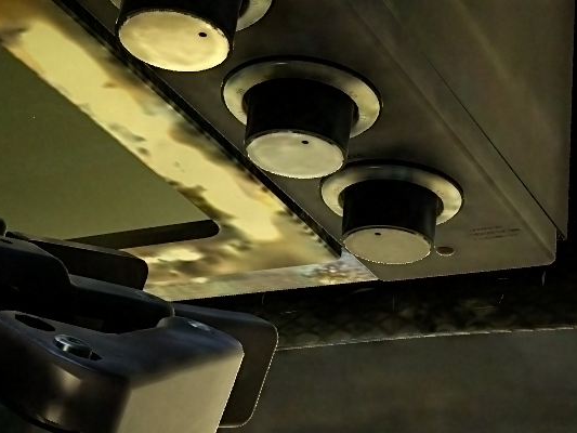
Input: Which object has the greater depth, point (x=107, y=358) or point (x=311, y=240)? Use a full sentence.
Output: In terms of distance to the camera, between point (x=107, y=358) and point (x=311, y=240) the larger belongs to point (x=311, y=240).
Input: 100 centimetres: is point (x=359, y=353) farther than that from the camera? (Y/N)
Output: N.
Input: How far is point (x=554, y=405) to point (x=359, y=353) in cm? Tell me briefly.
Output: Point (x=554, y=405) and point (x=359, y=353) are 8.3 centimetres apart.
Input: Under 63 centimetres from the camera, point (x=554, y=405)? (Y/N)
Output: Y.
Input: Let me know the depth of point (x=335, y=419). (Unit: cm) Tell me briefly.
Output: Point (x=335, y=419) sits 52.4 centimetres from the camera.
